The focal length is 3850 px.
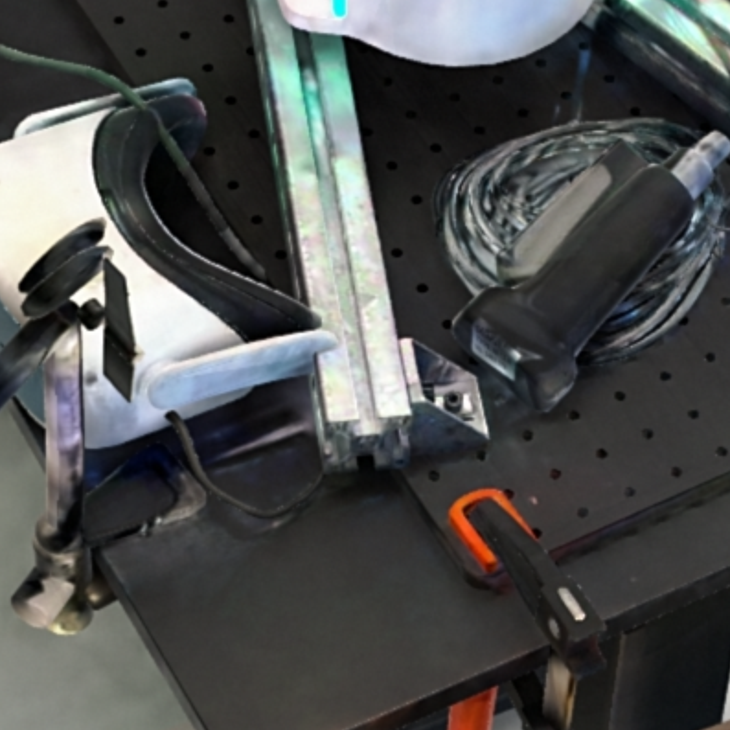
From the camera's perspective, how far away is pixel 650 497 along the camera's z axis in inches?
69.86

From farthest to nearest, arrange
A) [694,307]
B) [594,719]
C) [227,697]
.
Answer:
[594,719], [694,307], [227,697]

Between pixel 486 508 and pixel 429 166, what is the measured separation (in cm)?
22.4

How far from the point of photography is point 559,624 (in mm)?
1696

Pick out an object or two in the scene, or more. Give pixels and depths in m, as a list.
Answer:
- black cylindrical handle [574,280]: 1.788 m

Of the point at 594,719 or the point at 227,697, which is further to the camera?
the point at 594,719

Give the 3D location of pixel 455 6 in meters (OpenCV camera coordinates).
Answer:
(0.043, -0.172, 1.841)

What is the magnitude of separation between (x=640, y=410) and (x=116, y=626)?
3.029 ft

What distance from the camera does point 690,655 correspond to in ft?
6.473

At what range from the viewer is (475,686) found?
1731mm

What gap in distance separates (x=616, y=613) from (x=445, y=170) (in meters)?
0.266

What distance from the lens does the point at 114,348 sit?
1.608 meters

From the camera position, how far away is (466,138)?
6.260ft

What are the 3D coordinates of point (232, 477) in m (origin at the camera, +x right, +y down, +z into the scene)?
(-0.062, 0.052, 1.789)

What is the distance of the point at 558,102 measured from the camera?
1925 mm

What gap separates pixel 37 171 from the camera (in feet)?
5.886

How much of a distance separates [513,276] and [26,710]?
36.23 inches

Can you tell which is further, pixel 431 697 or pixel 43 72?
pixel 43 72
